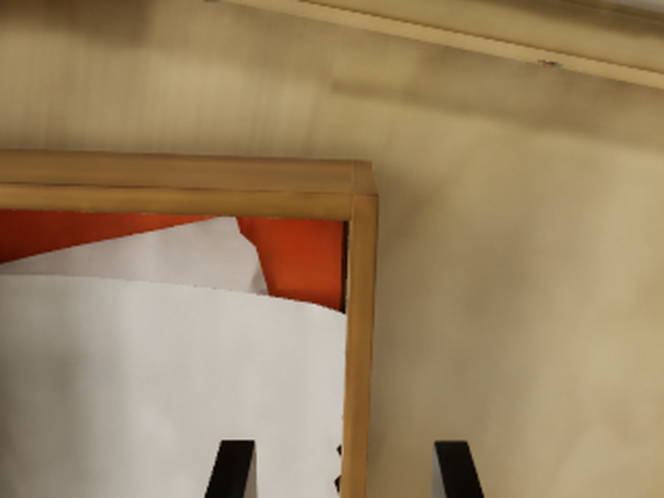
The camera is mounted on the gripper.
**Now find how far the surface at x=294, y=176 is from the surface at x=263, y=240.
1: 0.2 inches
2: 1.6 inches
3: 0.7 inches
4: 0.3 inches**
2: 1.6 inches

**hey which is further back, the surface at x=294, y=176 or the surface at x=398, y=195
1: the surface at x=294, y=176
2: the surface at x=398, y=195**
2: the surface at x=398, y=195

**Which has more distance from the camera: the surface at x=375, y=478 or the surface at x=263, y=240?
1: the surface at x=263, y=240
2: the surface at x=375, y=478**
2: the surface at x=375, y=478

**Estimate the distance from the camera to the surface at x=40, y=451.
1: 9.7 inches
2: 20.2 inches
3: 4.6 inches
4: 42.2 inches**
1: 9.7 inches

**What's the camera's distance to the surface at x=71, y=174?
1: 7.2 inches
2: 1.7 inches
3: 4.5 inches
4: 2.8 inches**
1: 7.2 inches

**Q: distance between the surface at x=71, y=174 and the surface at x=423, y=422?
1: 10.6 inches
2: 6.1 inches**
2: 6.1 inches

